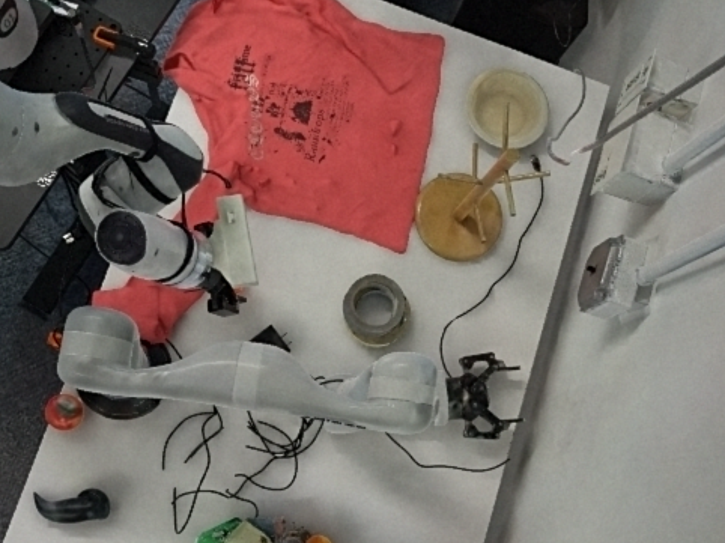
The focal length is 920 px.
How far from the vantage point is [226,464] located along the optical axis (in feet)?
5.08

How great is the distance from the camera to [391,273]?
1657 mm

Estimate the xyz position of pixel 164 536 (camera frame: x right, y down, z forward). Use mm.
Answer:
(-326, 437, 1509)

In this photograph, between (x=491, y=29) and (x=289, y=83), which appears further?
(x=491, y=29)

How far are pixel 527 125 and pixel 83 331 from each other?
929 millimetres

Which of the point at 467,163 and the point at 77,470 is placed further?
the point at 467,163

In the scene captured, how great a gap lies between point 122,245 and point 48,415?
443 mm

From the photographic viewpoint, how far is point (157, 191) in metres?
1.25

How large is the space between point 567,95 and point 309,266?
606 millimetres

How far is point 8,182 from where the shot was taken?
3.530 ft

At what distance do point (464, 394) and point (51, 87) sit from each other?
2.855 feet

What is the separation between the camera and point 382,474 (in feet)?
5.18

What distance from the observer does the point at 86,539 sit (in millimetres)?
1492

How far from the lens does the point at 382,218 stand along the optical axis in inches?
65.85

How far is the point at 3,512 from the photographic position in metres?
2.17

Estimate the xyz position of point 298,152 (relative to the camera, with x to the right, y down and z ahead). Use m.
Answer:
(-0.114, -0.213, 1.675)

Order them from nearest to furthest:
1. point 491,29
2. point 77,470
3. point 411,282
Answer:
point 77,470
point 411,282
point 491,29
